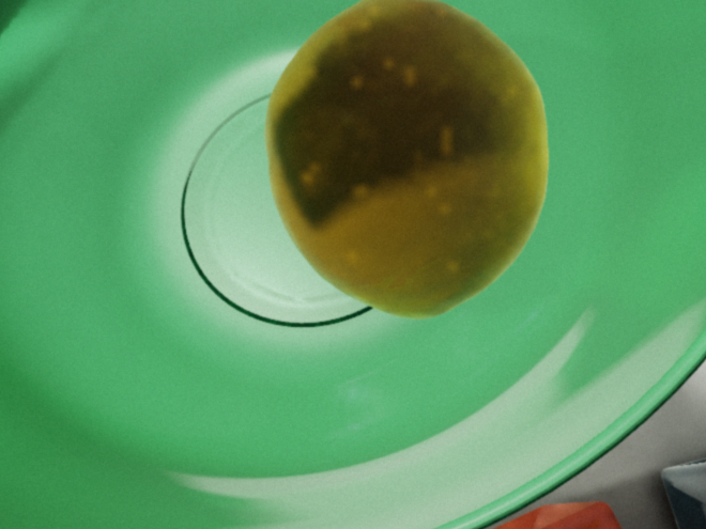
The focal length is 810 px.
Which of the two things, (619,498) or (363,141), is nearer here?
(363,141)

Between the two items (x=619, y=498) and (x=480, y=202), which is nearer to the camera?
(x=480, y=202)

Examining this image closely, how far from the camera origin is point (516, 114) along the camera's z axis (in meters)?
0.141

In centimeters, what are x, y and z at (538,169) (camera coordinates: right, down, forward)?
(3.4, -1.7, 14.7)

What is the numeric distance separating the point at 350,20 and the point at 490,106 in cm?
3.1

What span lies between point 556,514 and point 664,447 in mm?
41

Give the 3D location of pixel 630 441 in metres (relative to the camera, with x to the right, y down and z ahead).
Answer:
(0.058, 0.037, 0.166)

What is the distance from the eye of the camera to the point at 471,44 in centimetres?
14.1

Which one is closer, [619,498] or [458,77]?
[458,77]

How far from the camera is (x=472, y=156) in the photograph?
0.447 ft

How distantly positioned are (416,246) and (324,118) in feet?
0.089

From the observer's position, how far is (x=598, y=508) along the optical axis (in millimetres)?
112

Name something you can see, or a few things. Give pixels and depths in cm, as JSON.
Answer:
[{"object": "lemon", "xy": [393, 124], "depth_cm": 13.5}]

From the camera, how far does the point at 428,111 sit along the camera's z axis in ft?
0.442

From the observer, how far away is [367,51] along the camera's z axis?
0.456ft

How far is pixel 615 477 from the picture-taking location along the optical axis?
0.540 ft

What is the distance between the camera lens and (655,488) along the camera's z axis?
0.536ft
